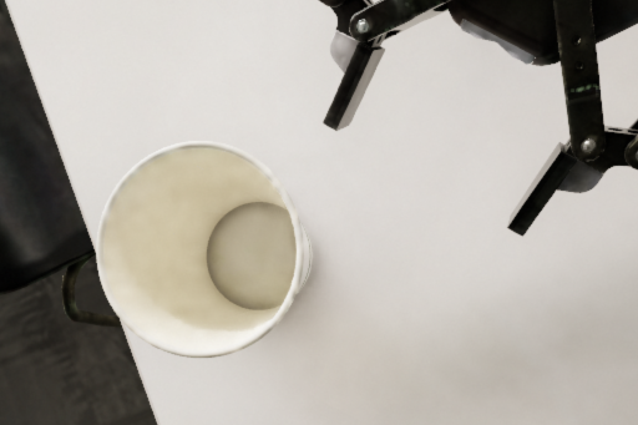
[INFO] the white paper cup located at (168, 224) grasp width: 89 millimetres
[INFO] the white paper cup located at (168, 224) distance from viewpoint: 288 millimetres
